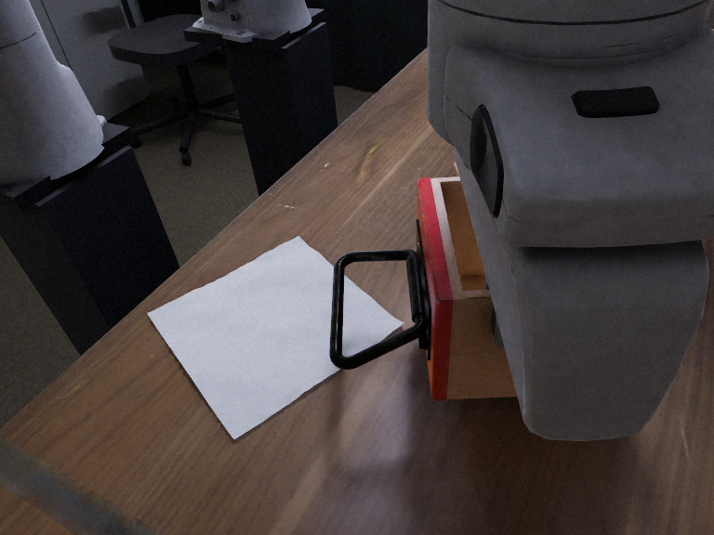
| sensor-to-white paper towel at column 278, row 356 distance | 397 mm |
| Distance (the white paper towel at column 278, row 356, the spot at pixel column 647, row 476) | 251 mm |
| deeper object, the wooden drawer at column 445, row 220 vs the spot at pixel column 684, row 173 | the wooden drawer at column 445, row 220 |
